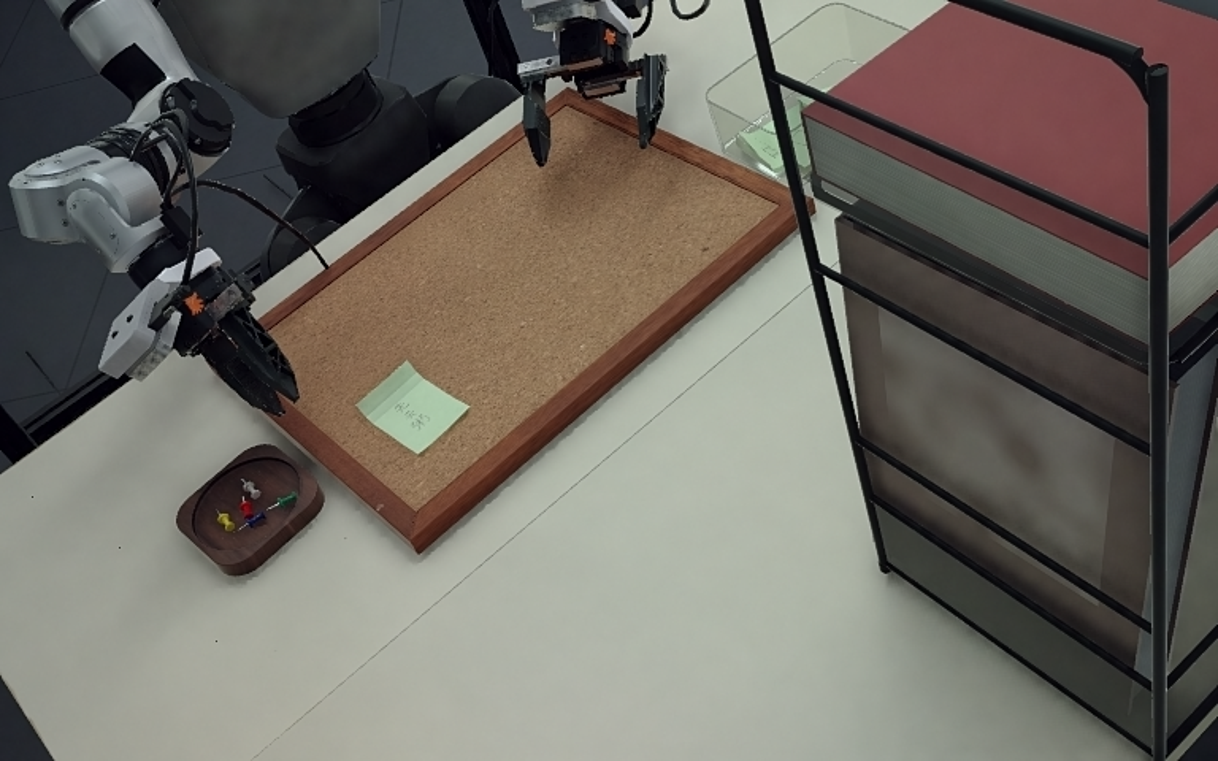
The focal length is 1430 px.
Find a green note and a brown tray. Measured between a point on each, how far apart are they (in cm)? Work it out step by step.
Green note: pixel (409, 398), depth ≈ 105.1 cm
Brown tray: pixel (218, 493), depth ≈ 104.3 cm
Offset in the image plane ≈ 15.5 cm
Depth offset = 105.1 − 104.3 = 0.8 cm
Total distance = √(offset in the image plane² + depth offset²) = √(15.5² + 0.8²) = 15.5 cm
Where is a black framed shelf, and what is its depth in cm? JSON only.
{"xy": [926, 178], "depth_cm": 55.9}
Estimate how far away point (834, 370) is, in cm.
72.8
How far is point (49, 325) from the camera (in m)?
2.622
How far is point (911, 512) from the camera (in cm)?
79.1
